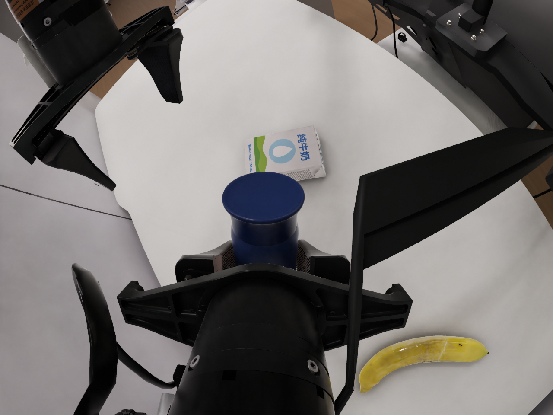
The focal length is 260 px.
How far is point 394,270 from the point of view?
0.30 meters

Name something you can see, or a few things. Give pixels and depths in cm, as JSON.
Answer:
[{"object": "yellow banana", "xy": [436, 349], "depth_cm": 23.6}]

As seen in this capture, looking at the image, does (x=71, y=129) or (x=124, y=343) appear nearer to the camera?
(x=124, y=343)

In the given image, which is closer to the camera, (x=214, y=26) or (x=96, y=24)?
(x=96, y=24)

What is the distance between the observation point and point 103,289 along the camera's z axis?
0.31 m

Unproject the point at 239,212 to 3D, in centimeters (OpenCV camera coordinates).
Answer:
(-2.0, 0.3, 13.9)

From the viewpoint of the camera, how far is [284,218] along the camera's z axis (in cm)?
13.7

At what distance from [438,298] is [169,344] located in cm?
40.9

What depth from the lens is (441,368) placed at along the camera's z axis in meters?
0.25

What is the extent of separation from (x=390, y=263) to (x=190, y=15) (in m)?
0.78

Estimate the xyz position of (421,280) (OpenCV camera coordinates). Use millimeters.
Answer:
(189, 96, 287)

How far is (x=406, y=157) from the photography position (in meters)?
0.32

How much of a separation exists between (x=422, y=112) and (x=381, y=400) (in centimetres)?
42.6

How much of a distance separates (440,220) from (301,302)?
0.254 ft

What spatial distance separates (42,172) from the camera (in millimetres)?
314

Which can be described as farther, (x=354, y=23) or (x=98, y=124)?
(x=354, y=23)

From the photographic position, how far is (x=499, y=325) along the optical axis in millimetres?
234

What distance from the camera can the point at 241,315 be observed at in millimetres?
88
